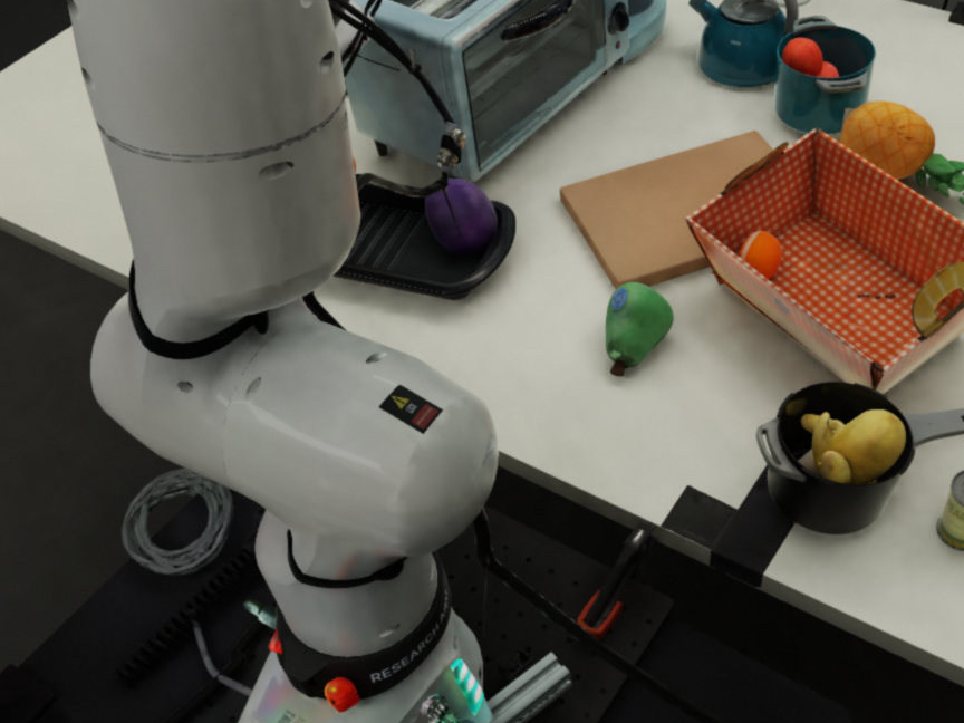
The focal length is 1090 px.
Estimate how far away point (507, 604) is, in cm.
97.4
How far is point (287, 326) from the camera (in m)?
0.605
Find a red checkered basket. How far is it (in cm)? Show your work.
Position in the image: (874, 252)
Edge pixels: (735, 177), (955, 337)
Size in the image = √((955 − 735)² + (337 − 177)²) = 272 px
Actual size ≈ 27.1 cm
Depth = focal length × actual size ÷ size in the image = 1090 × 27.1 ÷ 272 = 108.6 cm
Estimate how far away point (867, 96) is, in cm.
128.8
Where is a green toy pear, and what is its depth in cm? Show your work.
Position in the image: (632, 308)
Edge pixels: (606, 350), (658, 293)
Size in the image = √((658 − 606)² + (350 − 293)²) = 77 px
Actual size ≈ 7.5 cm
Depth = focal length × actual size ÷ size in the image = 1090 × 7.5 ÷ 77 = 106.2 cm
